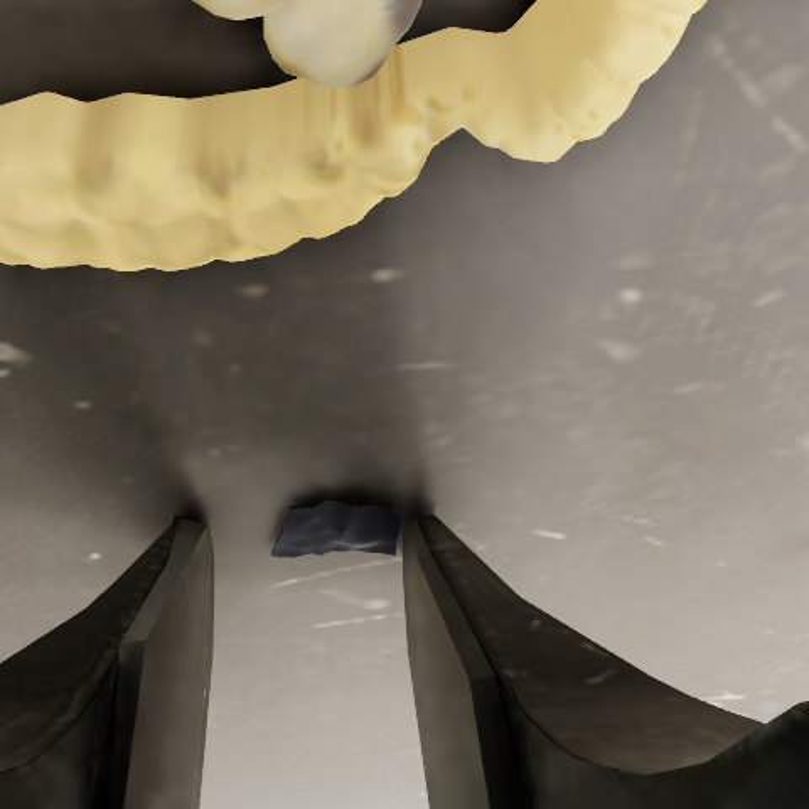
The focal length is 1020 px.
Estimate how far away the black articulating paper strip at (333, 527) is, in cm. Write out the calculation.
Actual size: about 1.7 cm
Endpoints: (283, 528), (401, 526)
Apparent size = sqrt((401 - 283)^2 + (528 - 526)^2) = 118 px
Distance from the camera = focal length * actual size / apparent size = 1020 * 1.7 / 118 = 14.7 cm
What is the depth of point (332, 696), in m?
0.194
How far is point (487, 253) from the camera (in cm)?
10.6
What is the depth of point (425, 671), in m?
0.124
